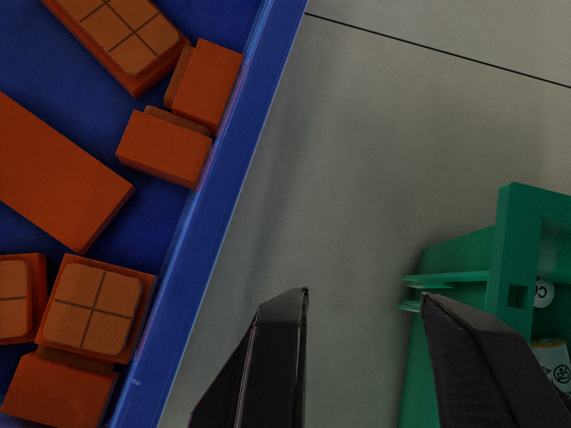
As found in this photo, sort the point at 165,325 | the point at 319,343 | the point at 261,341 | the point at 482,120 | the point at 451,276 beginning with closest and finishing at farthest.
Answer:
the point at 261,341 < the point at 165,325 < the point at 451,276 < the point at 319,343 < the point at 482,120

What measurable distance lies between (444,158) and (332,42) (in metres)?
0.076

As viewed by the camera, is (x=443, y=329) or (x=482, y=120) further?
(x=482, y=120)

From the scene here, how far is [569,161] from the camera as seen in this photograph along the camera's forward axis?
23.6 cm

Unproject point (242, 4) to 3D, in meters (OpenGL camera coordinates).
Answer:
(-0.019, 0.094, -0.212)

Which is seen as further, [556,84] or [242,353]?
[556,84]

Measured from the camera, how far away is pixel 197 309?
13.4 cm

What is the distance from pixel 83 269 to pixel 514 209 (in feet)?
0.460

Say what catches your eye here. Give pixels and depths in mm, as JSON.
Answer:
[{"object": "square orange brick", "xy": [113, 295], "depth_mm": 163}, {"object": "small orange brick", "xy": [149, 142], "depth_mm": 180}, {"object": "long orange brick", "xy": [46, 189], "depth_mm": 173}]

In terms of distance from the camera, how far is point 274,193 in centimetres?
20.6

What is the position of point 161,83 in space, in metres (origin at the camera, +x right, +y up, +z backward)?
(-0.053, 0.056, -0.201)

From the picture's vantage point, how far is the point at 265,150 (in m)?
0.209

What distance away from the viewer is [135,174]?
194 mm

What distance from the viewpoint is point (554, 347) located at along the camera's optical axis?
0.659ft

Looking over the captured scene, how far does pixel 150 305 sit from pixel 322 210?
83 millimetres

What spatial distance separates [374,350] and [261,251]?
0.215 ft

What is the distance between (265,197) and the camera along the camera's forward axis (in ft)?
0.674

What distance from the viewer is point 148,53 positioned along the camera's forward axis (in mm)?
187
